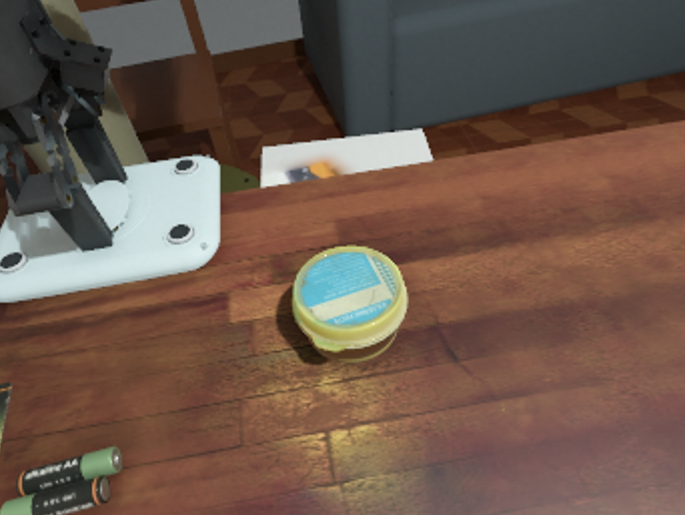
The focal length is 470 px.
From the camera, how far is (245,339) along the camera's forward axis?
30.4 cm

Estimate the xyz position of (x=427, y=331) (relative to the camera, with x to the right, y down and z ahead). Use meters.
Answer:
(0.054, 0.048, 0.298)

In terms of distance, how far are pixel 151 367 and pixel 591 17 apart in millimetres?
1914

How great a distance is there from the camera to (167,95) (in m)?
1.229

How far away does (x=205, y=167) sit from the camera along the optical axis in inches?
16.27

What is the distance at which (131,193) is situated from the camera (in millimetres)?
390

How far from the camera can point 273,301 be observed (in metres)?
0.324

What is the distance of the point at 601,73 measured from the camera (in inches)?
72.79

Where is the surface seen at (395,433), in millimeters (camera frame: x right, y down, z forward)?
(29, 98, 253)

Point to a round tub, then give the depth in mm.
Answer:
[361,353], 277 mm

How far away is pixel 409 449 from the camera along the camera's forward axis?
247mm

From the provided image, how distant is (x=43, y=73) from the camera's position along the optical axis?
0.942 feet

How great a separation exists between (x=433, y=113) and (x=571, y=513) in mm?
1706

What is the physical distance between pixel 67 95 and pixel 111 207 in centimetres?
8.5

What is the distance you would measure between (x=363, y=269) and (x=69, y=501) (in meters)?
0.198

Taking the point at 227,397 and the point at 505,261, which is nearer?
the point at 227,397

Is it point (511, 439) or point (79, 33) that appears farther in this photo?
point (79, 33)

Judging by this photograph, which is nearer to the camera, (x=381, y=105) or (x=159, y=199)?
(x=159, y=199)
